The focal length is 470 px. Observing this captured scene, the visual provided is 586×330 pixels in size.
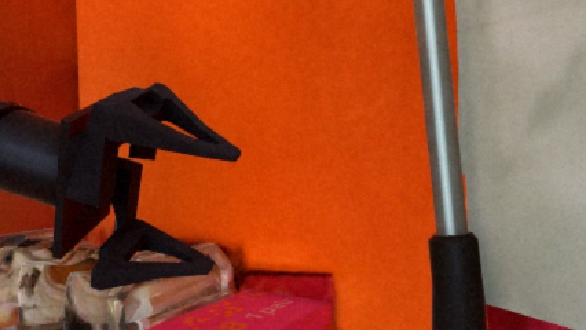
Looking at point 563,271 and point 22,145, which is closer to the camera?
point 563,271

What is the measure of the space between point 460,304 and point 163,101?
22.1cm

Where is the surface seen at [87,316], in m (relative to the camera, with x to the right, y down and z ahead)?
(-0.281, 0.208, 0.653)

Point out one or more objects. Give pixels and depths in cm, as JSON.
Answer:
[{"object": "pole", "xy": [458, 308], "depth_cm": 22.7}]

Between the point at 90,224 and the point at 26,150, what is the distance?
7.4 cm

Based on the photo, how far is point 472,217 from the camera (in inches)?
9.26

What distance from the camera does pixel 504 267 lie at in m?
0.220

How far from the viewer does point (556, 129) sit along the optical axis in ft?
0.632

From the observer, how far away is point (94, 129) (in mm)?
285

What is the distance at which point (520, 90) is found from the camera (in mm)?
207

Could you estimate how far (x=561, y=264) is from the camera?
0.193 metres

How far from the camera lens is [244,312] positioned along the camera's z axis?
0.704 metres

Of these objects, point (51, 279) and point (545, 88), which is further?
point (51, 279)

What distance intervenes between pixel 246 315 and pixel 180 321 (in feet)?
0.309

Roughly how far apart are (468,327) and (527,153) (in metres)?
0.090

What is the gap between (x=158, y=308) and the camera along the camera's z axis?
721 millimetres

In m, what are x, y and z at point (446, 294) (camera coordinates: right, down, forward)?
(0.076, 0.065, 0.230)

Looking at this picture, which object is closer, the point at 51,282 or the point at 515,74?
the point at 515,74
